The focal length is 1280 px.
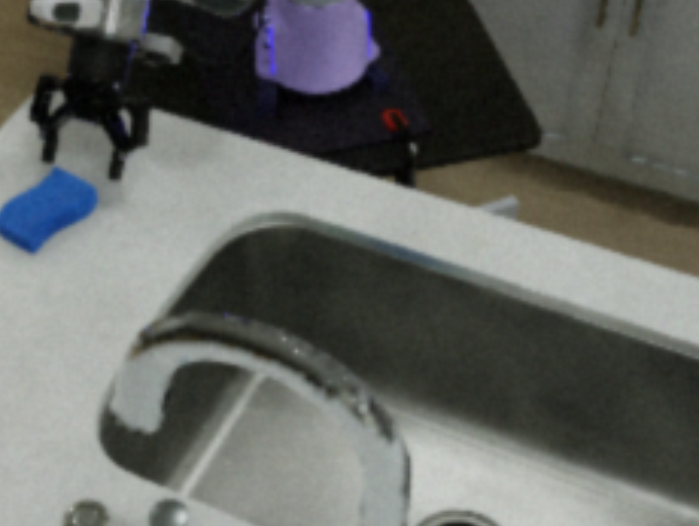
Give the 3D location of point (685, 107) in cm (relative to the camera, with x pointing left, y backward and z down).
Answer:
(-66.1, -262.0, -30.5)

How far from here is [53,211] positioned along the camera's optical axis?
4.876 feet

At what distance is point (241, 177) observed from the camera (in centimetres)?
156.7

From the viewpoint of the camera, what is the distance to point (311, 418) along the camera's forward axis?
1614mm

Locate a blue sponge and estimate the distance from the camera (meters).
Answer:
(37, 211), 1.486 meters

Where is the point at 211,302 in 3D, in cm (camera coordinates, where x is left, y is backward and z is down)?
(16.7, -153.5, 4.8)

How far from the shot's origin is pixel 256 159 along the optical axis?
1.590 metres

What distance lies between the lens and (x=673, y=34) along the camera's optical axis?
2.520 m

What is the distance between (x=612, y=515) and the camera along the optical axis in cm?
152.7

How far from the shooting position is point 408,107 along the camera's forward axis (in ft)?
6.326

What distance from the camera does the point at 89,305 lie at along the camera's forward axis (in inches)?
55.89
